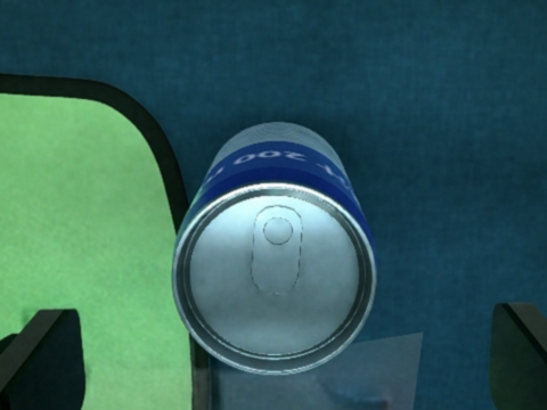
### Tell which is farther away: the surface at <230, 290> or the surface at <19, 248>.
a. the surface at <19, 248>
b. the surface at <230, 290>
a.

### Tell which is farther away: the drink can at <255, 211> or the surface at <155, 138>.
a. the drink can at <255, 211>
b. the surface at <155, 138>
b.

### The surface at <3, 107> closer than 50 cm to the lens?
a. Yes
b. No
a.

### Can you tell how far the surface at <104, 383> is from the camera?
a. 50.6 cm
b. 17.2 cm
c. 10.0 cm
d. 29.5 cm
d.

